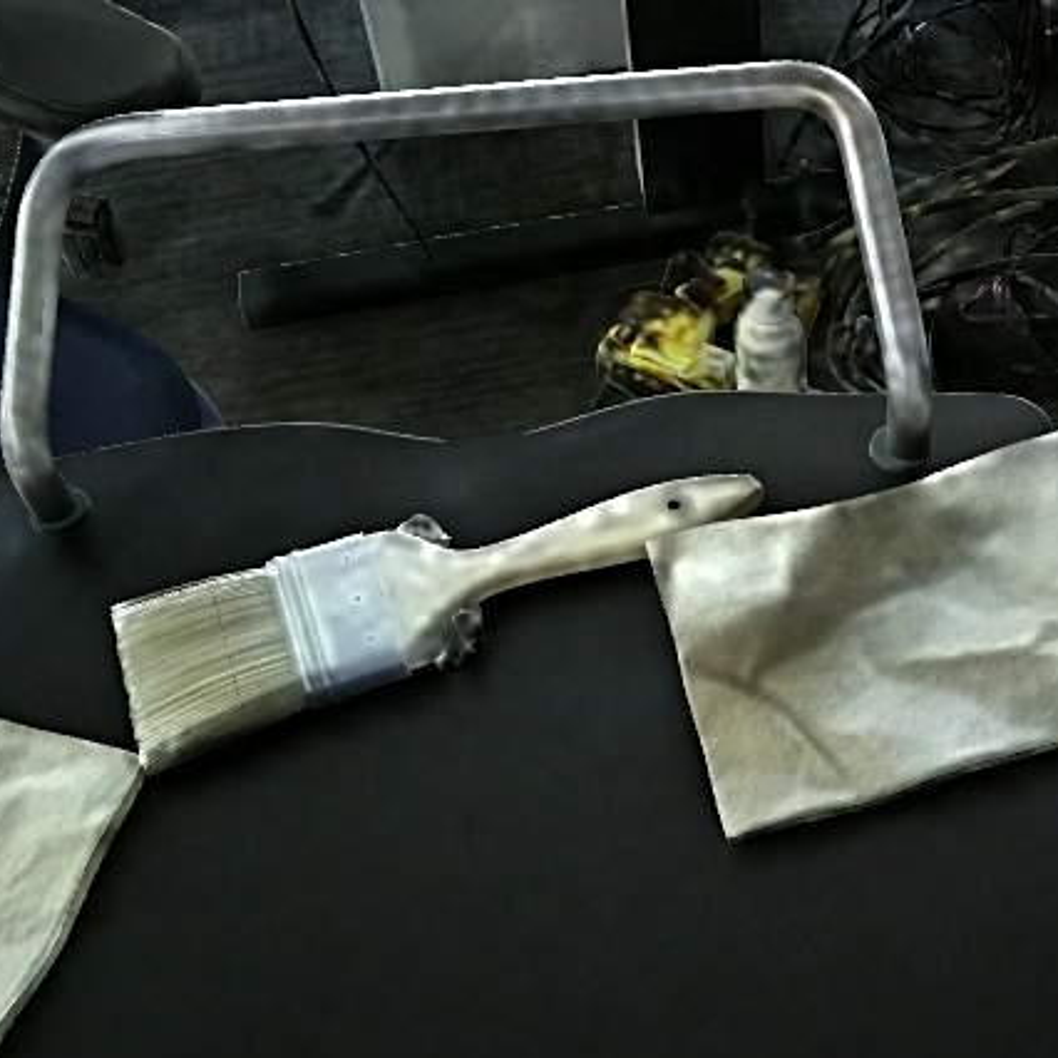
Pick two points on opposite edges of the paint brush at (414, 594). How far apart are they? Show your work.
Physical size: about 20.7 cm
Edge pixels: (127, 692), (756, 480)
Size in the image = sqrt((756 - 127)^2 + (692 - 480)^2) = 664 px
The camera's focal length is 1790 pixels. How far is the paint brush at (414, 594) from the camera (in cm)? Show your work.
Distance from the camera = focal length * physical size / size in the image = 1790 * 20.7 / 664 = 55.8 cm
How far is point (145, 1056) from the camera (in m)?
0.48
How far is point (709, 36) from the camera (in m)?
1.54
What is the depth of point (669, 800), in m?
0.52
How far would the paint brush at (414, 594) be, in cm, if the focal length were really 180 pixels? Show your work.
Distance from the camera = focal length * physical size / size in the image = 180 * 20.7 / 664 = 5.6 cm
